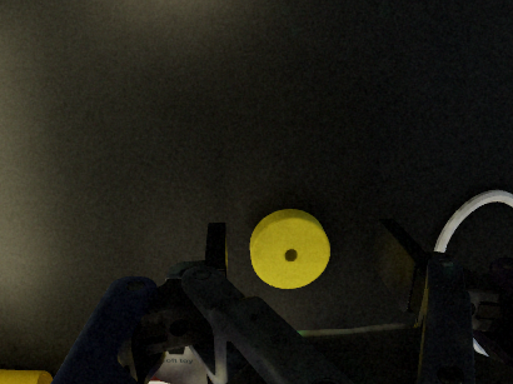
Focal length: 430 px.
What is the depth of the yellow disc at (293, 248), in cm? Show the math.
Actual span ~ 3.4 cm
Edges: (250, 248), (330, 248)
Span in pixels = 330 - 250 = 80 px
Distance = focal length * actual span / span in pixels = 430 * 3.4 / 80 = 18.3 cm
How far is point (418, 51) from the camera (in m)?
0.16
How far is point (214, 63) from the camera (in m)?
0.16
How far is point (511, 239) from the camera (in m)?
0.19
